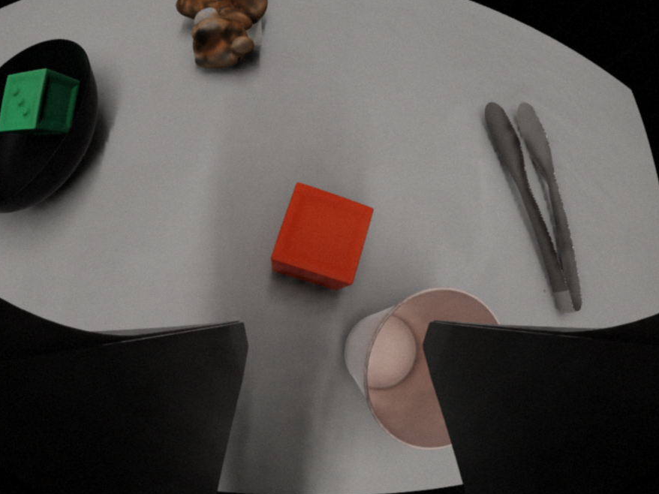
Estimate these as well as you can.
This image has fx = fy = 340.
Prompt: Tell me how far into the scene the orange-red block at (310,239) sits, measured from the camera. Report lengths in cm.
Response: 21.5 cm

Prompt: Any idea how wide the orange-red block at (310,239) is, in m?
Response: 0.054 m

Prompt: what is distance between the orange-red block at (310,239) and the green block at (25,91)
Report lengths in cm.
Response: 28.3 cm

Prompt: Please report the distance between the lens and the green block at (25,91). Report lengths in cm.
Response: 18.0 cm

